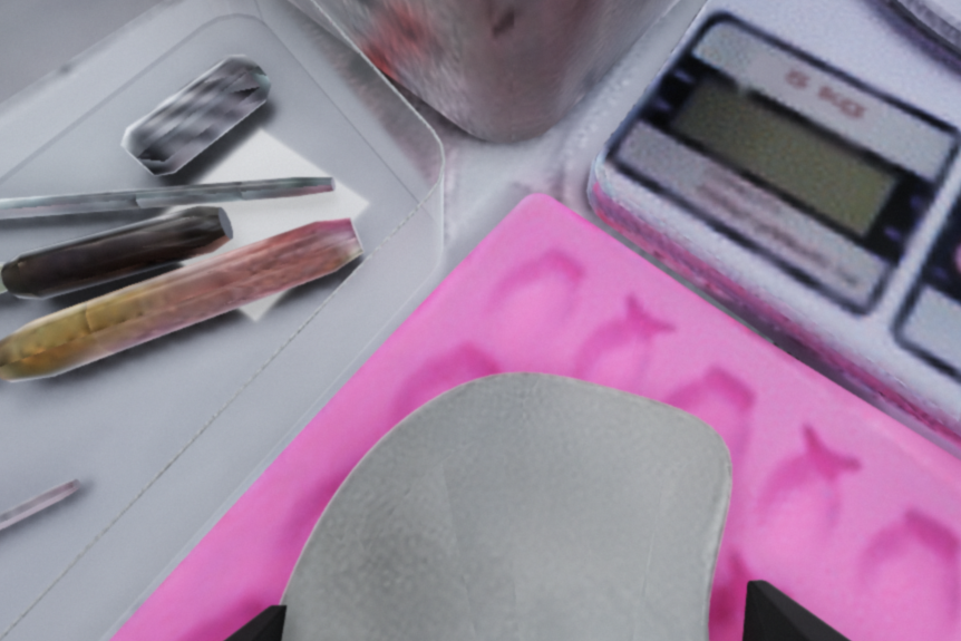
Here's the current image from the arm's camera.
Is the long thin rod at 66,202 less than 30 cm from the gripper's fingertips?
yes
Where does the short striped cylinder at 201,99 lie vertically with respect to the gripper's line of approach, according to the wrist camera, in centimeters? Positive means up.
8.7
Checking: how far is the short striped cylinder at 201,99 from my camera right now, in centimeters?
13.6
From the jaws, how far left or right is the short striped cylinder at 201,99, in centimeters? Positive means right.
-7.5
